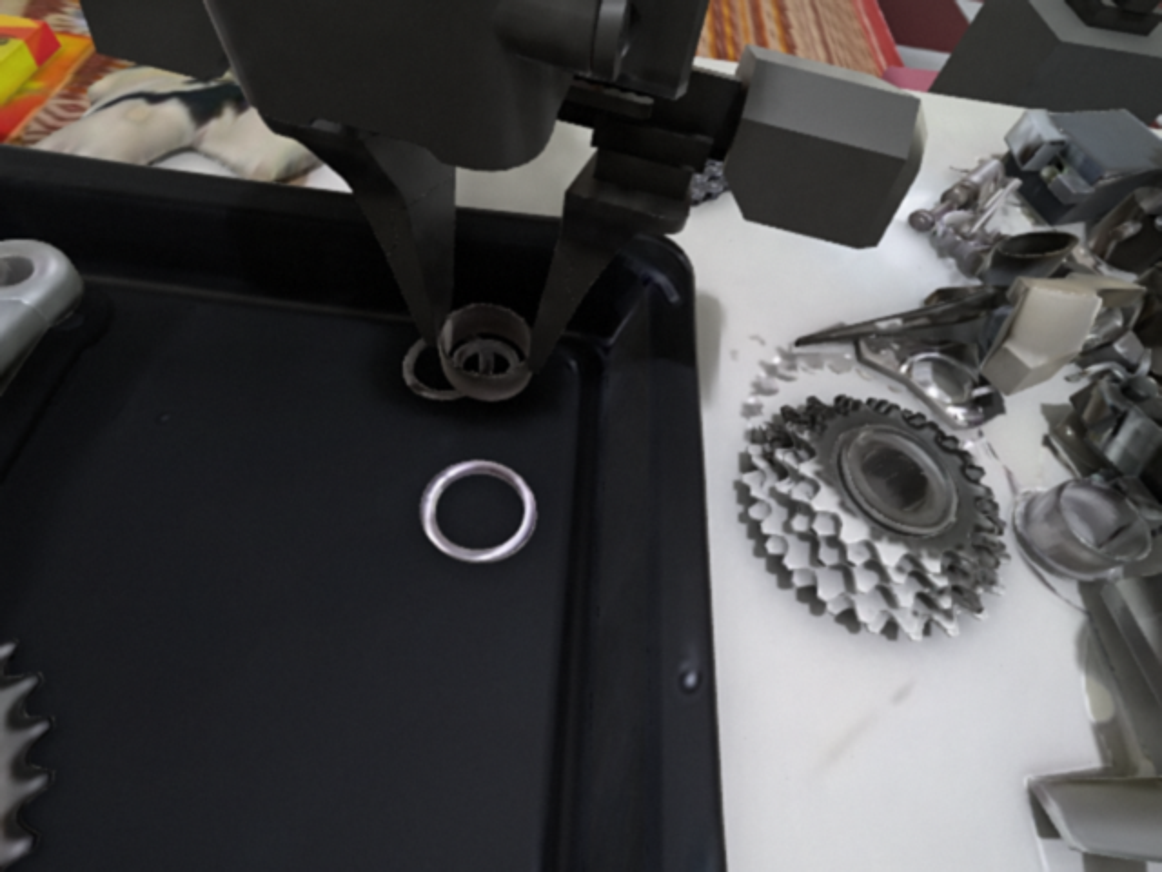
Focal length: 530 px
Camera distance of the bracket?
Looks like 19.4 centimetres.

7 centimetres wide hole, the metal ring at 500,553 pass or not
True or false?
True

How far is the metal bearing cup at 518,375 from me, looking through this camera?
Roughly 18.2 centimetres from the viewpoint.

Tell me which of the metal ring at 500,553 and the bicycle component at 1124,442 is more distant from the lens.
The bicycle component is further away.

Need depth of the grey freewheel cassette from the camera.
I'd estimate 17.1 centimetres.

